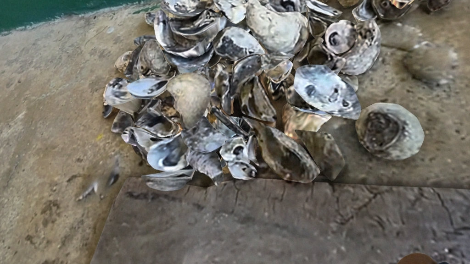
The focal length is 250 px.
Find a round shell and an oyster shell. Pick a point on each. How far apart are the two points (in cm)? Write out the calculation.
Round shell: at (391, 132), depth ≈ 21.2 cm
Oyster shell: at (185, 89), depth ≈ 21.9 cm
Difference across the image ≈ 18.3 cm
Depth difference = 21.9 - 21.2 = 0.7 cm
Straight-line distance = √(difference across the image² + depth difference²) = √(18.3² + 0.7²) = 18.3 cm
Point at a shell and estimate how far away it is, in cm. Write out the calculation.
Location: (321, 144)
Opposite edges: (312, 156), (334, 141)
Apparent size = √((334 - 312)² + (156 - 141)²) = 27 px
True size ≈ 2.4 cm
Depth = focal length · true size / apparent size = 250 · 2.4 / 27 = 22.2 cm
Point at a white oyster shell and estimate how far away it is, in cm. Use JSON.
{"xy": [324, 84], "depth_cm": 22.6}
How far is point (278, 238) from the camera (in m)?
0.20
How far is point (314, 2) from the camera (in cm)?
29.5
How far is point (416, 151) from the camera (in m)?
0.20
